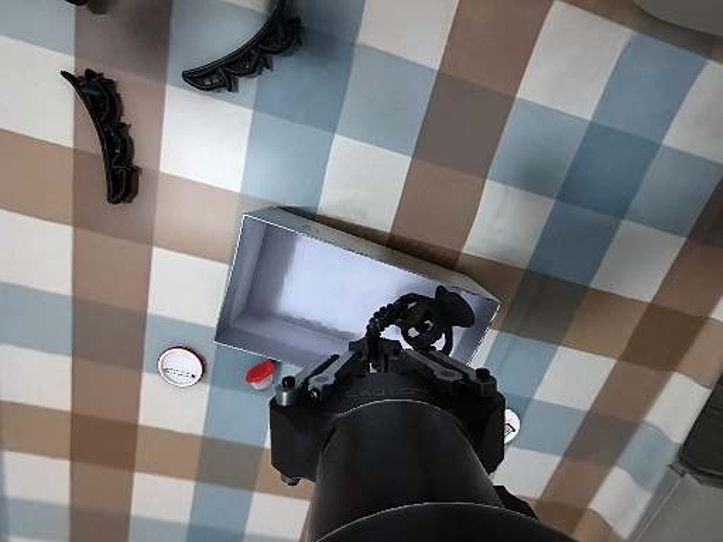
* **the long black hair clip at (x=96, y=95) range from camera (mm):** 214
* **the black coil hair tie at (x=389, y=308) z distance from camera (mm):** 222
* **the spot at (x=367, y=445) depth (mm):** 71
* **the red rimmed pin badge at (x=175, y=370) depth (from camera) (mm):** 283
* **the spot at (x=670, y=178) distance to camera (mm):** 250
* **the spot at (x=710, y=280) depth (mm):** 276
